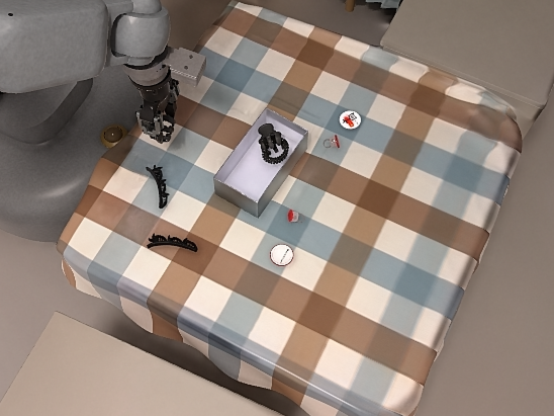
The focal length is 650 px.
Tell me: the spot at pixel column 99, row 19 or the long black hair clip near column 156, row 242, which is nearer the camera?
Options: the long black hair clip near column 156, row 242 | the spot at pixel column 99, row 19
the spot at pixel column 99, row 19
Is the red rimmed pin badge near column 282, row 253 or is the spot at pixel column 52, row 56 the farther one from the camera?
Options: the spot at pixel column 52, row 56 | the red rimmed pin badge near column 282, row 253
the red rimmed pin badge near column 282, row 253
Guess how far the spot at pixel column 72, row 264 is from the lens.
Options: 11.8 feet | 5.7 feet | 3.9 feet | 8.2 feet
3.9 feet
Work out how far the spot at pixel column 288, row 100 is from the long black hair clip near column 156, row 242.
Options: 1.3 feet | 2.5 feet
1.3 feet
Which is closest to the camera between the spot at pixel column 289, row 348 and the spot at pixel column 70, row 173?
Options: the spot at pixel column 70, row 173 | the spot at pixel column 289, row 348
the spot at pixel column 289, row 348
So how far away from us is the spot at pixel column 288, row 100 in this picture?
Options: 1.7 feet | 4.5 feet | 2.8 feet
4.5 feet
